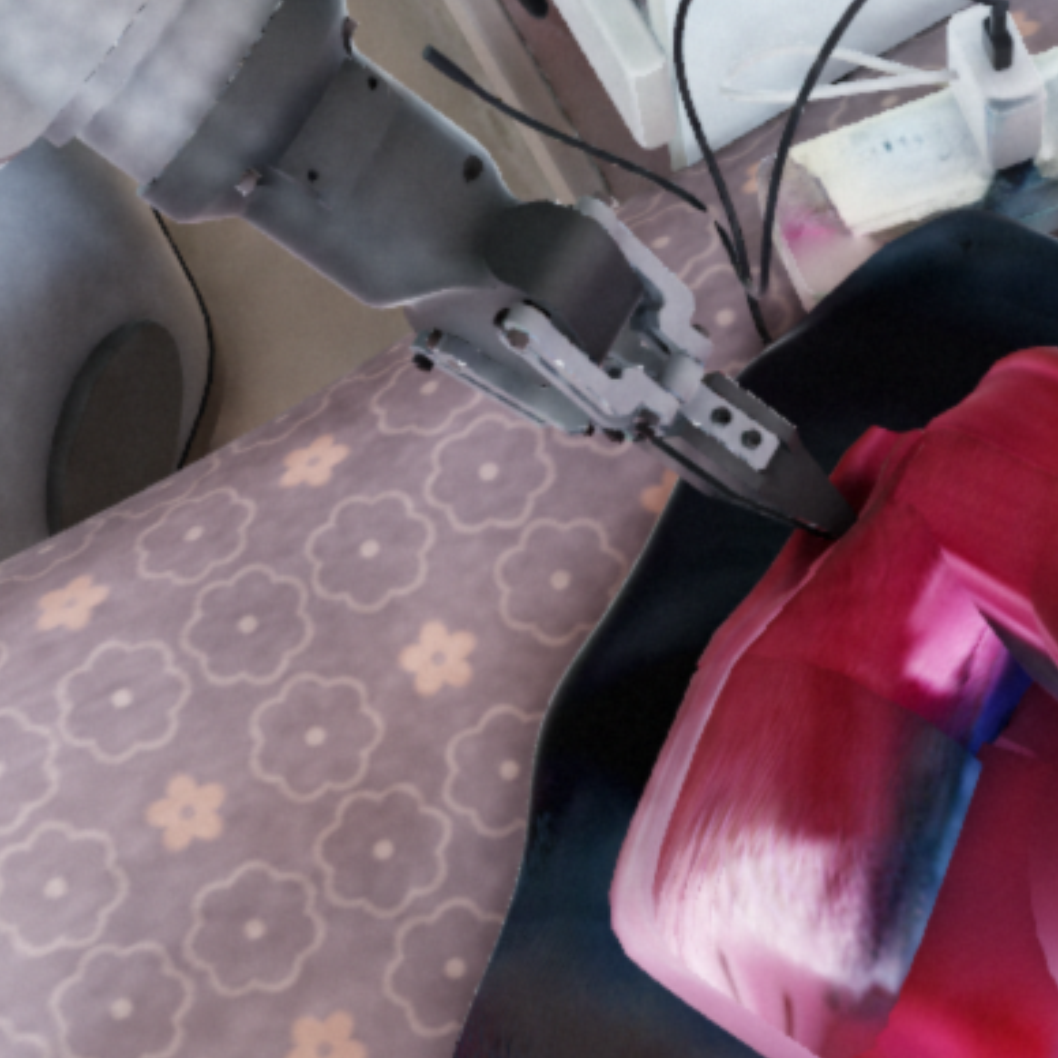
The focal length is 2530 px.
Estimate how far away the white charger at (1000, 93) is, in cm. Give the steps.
Physical size ~ 5.4 cm
Endpoints: (963, 11), (1029, 157)
Apparent size = sqrt((1029 - 963)**2 + (157 - 11)**2) = 160 px
Depth = focal length * physical size / apparent size = 2530 * 5.4 / 160 = 85.4 cm
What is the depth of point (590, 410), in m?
0.630
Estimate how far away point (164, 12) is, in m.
0.564
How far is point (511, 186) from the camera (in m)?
1.433
